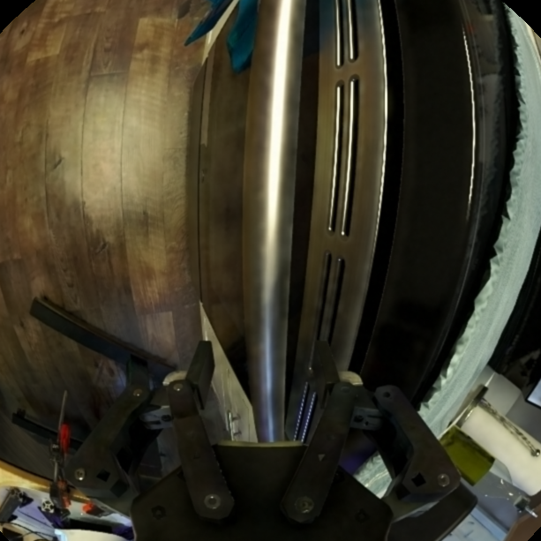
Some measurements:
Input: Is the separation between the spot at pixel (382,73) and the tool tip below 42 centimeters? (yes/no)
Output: Yes
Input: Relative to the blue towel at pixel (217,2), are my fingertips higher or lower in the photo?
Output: The fingertips are lower in the photo.
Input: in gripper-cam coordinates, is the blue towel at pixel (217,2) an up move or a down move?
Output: Up, toward the blue towel at pixel (217,2).
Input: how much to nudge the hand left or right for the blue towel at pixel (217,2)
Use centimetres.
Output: Something like 4.7 centimeters left.
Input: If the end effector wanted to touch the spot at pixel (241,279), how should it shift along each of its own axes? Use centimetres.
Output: The TCP reaches the spot at pixel (241,279) after a tool-frame translation of 3.7 centimeters left, 3.8 centimeters down and 22.0 centimeters forward.
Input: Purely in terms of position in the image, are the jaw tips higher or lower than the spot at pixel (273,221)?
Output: The jaw tips are lower in the image.
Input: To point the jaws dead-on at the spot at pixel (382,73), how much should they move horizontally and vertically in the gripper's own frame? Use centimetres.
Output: The in-plane displacement from the gripper axis to the spot at pixel (382,73) amounts to 6.7 centimeters right and 16.7 centimeters up.
